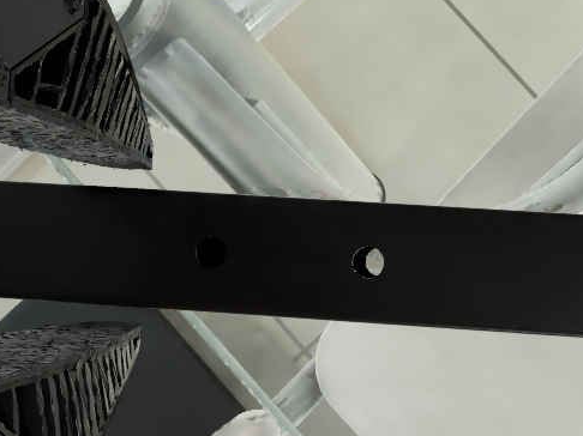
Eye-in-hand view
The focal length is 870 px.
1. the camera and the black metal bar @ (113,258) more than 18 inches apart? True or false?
False
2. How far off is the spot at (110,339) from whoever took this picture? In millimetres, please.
177 millimetres
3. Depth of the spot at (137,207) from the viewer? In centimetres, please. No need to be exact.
19 centimetres
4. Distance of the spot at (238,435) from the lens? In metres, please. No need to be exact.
0.33 metres
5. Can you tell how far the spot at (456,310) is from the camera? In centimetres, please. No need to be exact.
17 centimetres
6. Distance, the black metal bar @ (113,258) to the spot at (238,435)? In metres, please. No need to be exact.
0.16 metres
